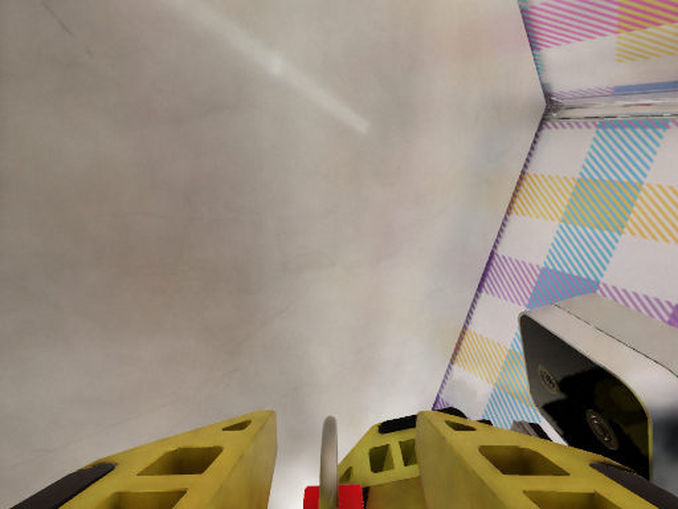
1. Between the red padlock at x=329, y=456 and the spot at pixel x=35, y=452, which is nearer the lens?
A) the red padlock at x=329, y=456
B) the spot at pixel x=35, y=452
A) the red padlock at x=329, y=456
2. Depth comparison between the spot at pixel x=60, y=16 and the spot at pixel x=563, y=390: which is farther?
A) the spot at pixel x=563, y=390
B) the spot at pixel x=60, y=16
B) the spot at pixel x=60, y=16
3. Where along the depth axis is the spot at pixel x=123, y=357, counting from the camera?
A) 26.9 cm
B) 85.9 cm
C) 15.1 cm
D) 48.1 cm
C) 15.1 cm
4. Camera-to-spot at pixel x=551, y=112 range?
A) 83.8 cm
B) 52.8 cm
B) 52.8 cm
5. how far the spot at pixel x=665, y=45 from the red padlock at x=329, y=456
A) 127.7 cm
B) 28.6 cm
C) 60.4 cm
C) 60.4 cm
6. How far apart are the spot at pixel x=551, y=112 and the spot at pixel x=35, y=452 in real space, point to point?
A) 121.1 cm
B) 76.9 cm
B) 76.9 cm
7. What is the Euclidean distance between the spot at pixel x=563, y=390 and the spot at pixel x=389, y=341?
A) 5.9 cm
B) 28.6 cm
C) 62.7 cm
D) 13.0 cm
B) 28.6 cm
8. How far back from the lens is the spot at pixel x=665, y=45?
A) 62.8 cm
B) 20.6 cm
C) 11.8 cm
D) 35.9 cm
D) 35.9 cm
